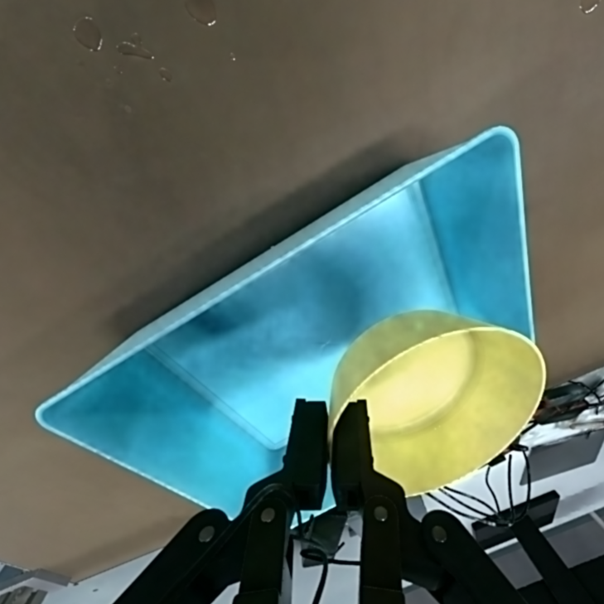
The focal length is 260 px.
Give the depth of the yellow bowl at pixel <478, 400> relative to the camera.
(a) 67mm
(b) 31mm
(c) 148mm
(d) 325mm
(c)

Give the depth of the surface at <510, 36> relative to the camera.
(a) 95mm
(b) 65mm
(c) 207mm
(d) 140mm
(c)

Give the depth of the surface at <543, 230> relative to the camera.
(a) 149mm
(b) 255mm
(b)

